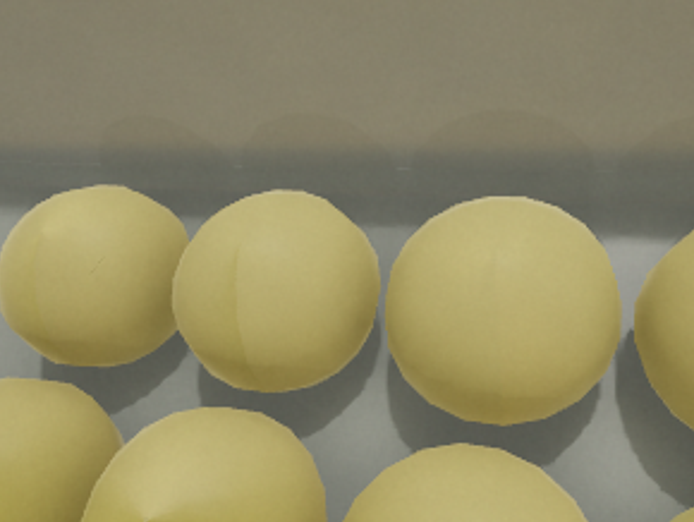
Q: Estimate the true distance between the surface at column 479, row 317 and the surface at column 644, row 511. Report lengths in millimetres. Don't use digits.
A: Thirty-seven millimetres
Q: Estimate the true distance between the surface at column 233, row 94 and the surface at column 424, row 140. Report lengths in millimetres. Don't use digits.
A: Thirty-seven millimetres
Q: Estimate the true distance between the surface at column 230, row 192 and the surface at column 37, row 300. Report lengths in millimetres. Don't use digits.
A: Forty-five millimetres
